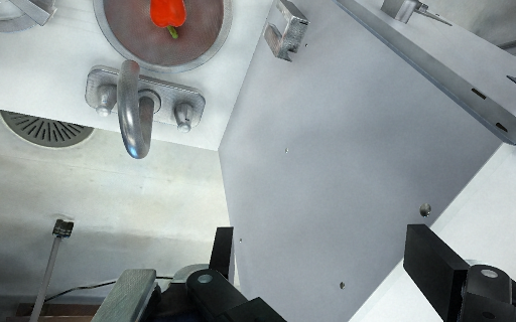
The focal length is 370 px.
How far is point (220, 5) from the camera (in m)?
0.473
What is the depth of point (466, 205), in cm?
18.0
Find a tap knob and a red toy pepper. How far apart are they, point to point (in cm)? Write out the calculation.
Tap knob: at (109, 92), depth ≈ 46.5 cm
Red toy pepper: at (160, 14), depth ≈ 47.3 cm
Offset in the image plane ≈ 11.8 cm
Depth offset = 47.3 - 46.5 = 0.8 cm
Distance = √(offset in the image plane² + depth offset²) = √(11.8² + 0.8²) = 11.8 cm
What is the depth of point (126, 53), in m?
0.477
